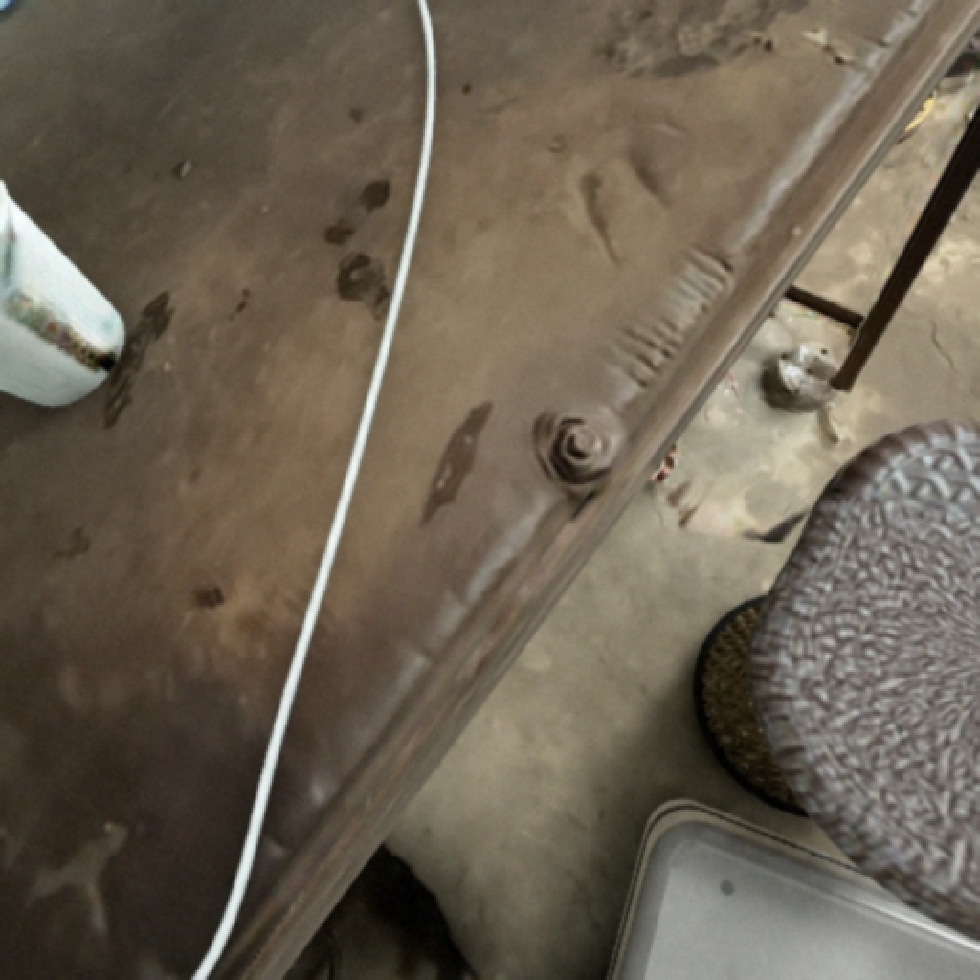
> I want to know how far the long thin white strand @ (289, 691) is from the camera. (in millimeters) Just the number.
140
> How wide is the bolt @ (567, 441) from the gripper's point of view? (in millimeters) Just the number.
16
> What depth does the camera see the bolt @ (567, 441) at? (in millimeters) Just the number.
143
